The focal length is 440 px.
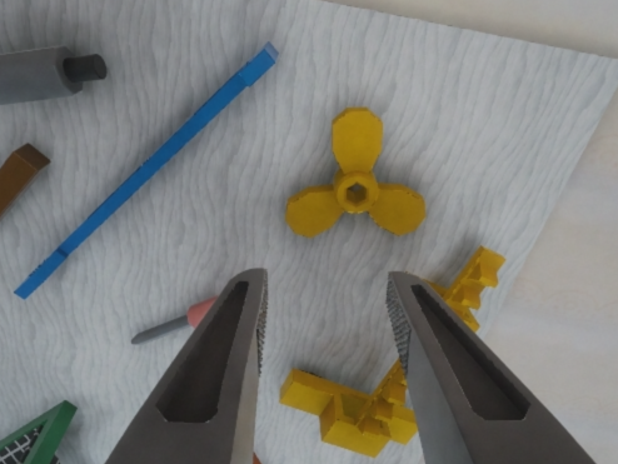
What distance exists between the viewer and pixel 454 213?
0.209 metres

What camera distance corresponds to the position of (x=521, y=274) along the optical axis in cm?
23.2

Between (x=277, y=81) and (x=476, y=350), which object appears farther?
(x=277, y=81)

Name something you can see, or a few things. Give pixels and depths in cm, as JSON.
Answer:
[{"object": "brown handle", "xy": [0, 191], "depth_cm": 19.1}, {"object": "black rod", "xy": [43, 78], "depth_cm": 16.1}, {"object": "long thin blue bar", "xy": [135, 180], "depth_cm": 19.3}, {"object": "yellow toy ship component", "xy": [330, 400], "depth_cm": 24.4}, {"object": "propeller", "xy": [309, 219], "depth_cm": 19.9}]

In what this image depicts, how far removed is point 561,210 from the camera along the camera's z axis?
0.213 metres

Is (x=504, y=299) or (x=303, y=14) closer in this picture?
(x=303, y=14)

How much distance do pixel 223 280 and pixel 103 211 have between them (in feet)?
0.218

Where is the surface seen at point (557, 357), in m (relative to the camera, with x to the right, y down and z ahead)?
(0.147, 0.074, 0.262)

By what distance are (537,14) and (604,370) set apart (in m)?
0.213

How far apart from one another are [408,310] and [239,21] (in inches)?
5.12

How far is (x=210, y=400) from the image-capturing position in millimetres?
72

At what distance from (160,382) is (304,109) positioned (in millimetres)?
138

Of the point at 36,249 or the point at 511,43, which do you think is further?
the point at 36,249

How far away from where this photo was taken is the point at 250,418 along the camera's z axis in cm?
8.1

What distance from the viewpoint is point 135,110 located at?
0.185m

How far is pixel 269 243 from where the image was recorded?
218 millimetres

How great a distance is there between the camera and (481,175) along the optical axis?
0.199 meters

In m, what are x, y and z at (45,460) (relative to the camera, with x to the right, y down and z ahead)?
(-0.150, 0.131, 0.246)
